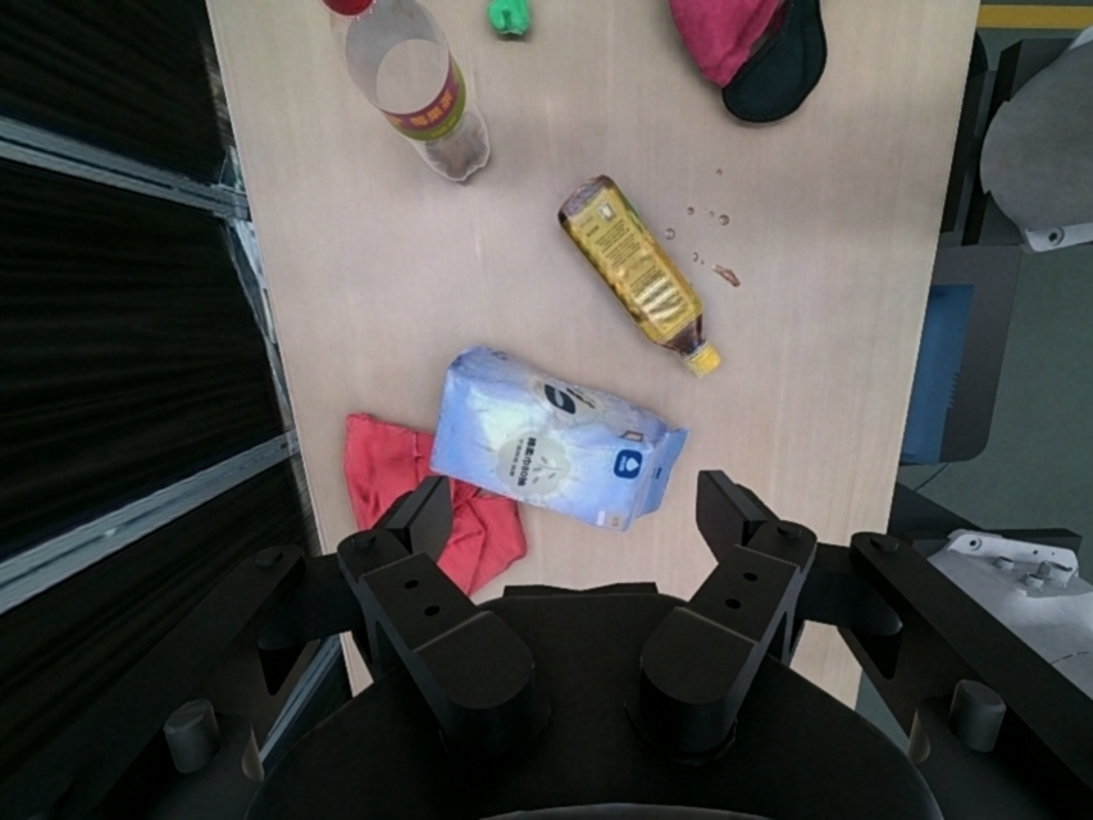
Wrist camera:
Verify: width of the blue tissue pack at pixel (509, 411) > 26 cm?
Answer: no
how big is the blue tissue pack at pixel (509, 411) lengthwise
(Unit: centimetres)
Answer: 24.4 cm
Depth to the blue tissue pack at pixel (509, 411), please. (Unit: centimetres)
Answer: 39.0 cm
